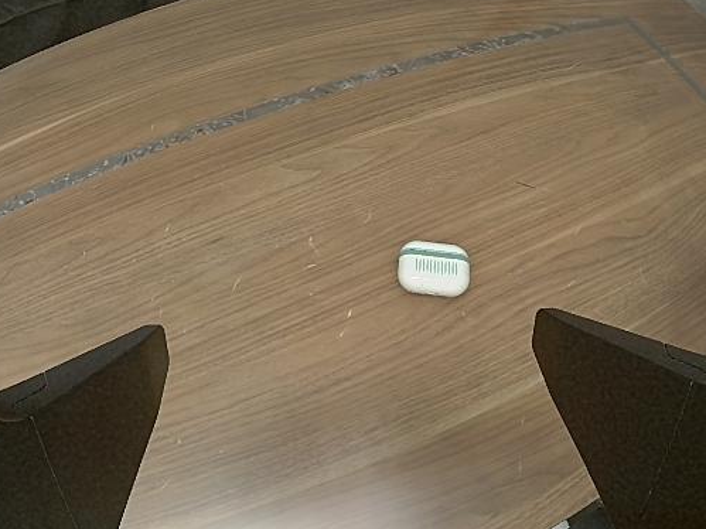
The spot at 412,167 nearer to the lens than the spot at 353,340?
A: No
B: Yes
A
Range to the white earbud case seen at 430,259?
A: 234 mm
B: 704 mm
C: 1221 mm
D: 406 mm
D
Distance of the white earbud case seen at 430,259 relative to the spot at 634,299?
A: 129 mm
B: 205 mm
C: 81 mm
B
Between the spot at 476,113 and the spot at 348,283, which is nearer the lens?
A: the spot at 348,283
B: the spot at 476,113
A
